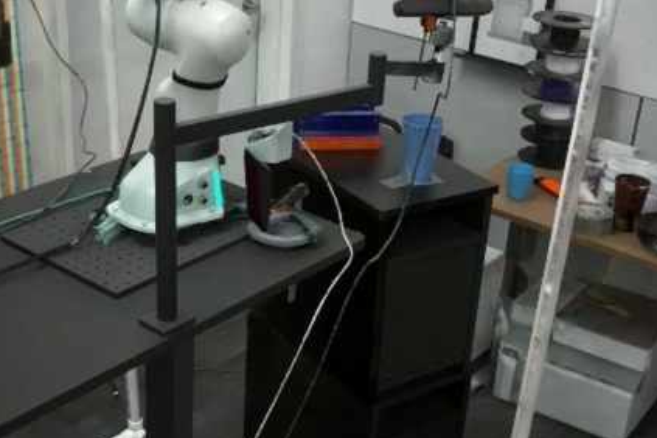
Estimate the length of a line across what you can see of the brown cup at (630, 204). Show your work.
Physical span ≈ 15.1 cm
Endpoints: (628, 232), (634, 174)
Apparent span = √((634 - 628)² + (232 - 174)²) = 58 px
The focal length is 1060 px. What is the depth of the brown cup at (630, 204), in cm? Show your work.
Depth = focal length × physical span / apparent span = 1060 × 15.1 / 58 = 276.0 cm
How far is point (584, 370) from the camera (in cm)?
311.8
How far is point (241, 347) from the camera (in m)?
3.503
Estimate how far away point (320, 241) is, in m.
1.975
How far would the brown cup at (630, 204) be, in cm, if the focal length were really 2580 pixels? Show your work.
Depth = focal length × physical span / apparent span = 2580 × 15.1 / 58 = 671.7 cm
